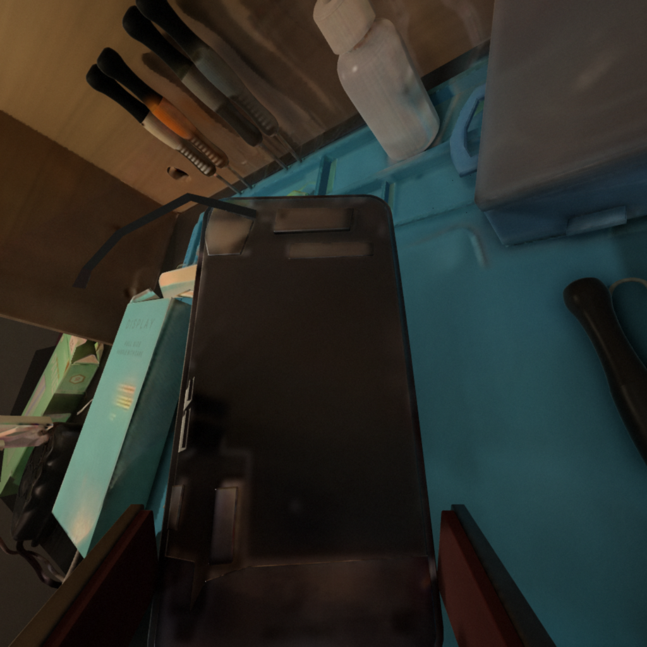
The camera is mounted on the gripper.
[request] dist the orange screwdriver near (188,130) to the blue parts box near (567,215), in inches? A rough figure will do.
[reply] approx 11in
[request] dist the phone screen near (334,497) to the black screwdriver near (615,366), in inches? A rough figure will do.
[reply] approx 4in
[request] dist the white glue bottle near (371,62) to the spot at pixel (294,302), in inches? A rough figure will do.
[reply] approx 5in
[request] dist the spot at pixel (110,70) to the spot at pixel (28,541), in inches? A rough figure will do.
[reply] approx 59in
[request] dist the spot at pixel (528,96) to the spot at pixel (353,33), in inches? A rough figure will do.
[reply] approx 3in
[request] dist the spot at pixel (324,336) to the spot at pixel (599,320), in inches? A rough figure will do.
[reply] approx 4in
